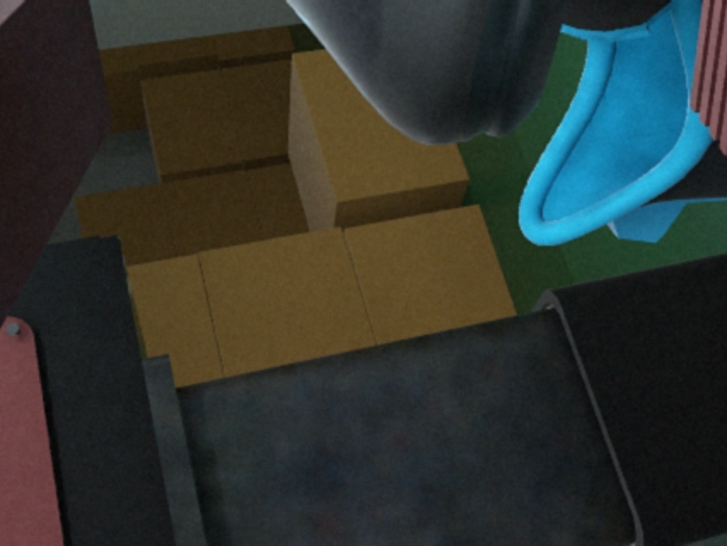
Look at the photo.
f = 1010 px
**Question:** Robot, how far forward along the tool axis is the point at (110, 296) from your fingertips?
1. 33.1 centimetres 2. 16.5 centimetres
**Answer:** 1

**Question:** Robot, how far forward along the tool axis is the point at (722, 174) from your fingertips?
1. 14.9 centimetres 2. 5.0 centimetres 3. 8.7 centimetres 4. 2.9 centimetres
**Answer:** 1

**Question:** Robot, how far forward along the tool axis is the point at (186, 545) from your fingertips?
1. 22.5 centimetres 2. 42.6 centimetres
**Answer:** 1

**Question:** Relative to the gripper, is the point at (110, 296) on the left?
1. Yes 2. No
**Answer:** 1

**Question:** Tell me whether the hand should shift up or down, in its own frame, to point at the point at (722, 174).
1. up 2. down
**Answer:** 2

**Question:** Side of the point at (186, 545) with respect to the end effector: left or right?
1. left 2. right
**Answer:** 1

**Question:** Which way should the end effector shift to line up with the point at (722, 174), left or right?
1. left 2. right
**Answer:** 2

